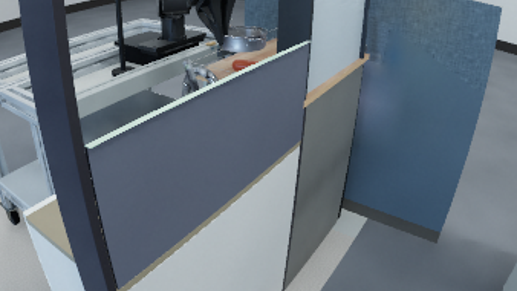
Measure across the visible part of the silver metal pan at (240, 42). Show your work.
Actual span: about 7.8 cm
Edges: (223, 39), (266, 39)
Apparent span = 266 - 223 = 43 px
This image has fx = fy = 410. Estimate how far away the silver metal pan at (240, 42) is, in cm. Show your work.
Depth = focal length * actual span / apparent span = 410 * 7.8 / 43 = 74.4 cm
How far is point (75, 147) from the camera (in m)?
0.335
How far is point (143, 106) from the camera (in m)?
1.129
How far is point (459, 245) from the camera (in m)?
1.080
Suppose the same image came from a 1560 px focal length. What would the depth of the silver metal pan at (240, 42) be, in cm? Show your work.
Depth = focal length * actual span / apparent span = 1560 * 7.8 / 43 = 283.0 cm
